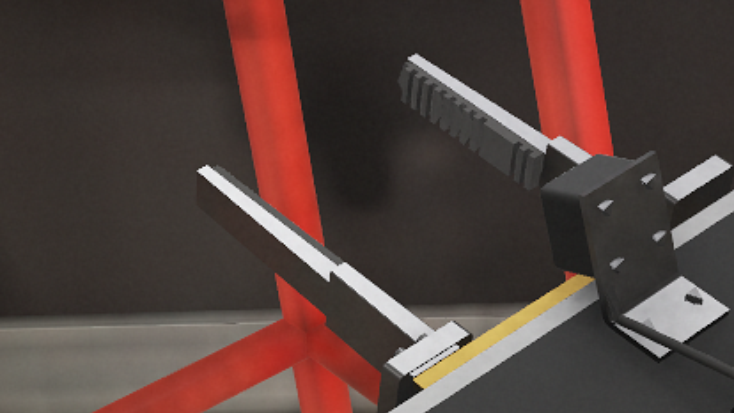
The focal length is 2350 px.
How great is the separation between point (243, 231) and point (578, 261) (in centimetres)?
10.0

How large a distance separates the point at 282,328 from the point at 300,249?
0.86m

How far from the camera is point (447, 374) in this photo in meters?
0.57

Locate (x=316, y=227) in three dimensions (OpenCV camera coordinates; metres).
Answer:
(-0.031, 0.013, 1.436)

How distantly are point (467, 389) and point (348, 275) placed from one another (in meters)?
0.06

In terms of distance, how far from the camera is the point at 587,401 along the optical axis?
22.22 inches

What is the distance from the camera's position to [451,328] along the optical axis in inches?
22.97

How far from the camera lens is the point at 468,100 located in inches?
26.53

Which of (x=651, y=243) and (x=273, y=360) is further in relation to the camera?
(x=273, y=360)

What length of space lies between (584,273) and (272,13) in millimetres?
748

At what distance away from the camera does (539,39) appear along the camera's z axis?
114.0 cm

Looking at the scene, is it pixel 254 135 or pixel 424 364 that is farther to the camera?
pixel 254 135

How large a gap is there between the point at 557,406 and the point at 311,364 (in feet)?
3.11

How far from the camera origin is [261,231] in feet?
2.06

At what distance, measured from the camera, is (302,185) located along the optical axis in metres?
1.41

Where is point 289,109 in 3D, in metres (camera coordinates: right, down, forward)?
(-0.045, -0.057, 1.365)

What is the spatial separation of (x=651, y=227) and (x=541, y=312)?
35 millimetres

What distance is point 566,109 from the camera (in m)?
1.15

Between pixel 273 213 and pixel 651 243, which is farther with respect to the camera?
pixel 273 213

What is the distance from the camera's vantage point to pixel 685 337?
581 millimetres

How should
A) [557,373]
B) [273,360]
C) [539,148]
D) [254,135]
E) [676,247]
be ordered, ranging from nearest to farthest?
[557,373] < [676,247] < [539,148] < [254,135] < [273,360]

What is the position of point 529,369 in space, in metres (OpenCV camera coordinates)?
(0.039, 0.040, 0.571)

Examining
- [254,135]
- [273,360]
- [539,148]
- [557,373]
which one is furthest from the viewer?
[273,360]
